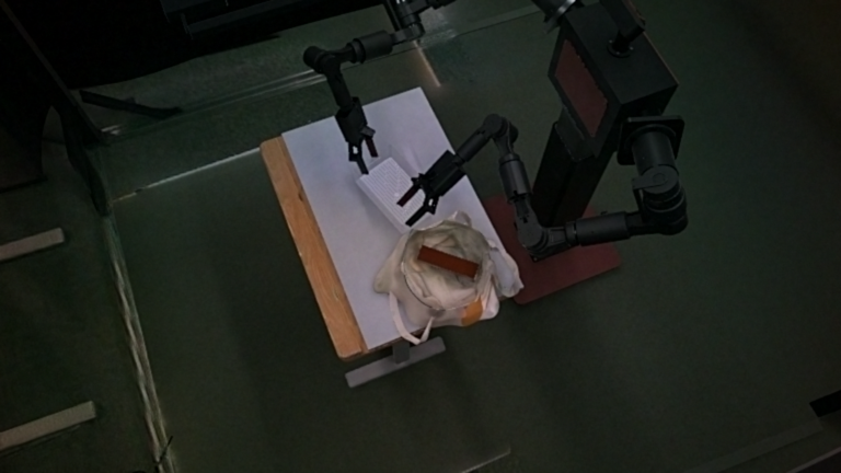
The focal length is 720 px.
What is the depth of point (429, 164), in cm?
233.1
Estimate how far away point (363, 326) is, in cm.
210.1
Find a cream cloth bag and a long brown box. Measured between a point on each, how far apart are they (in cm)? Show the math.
Cream cloth bag: pixel (413, 281), depth ≈ 208.8 cm
Long brown box: pixel (454, 262), depth ≈ 210.9 cm
Gap across the image ≈ 13.5 cm
Depth gap = 210.9 - 208.8 = 2.1 cm
Total distance = sqrt(gap across the image^2 + depth gap^2) = sqrt(13.5^2 + 2.1^2) = 13.7 cm
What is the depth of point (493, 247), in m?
2.21
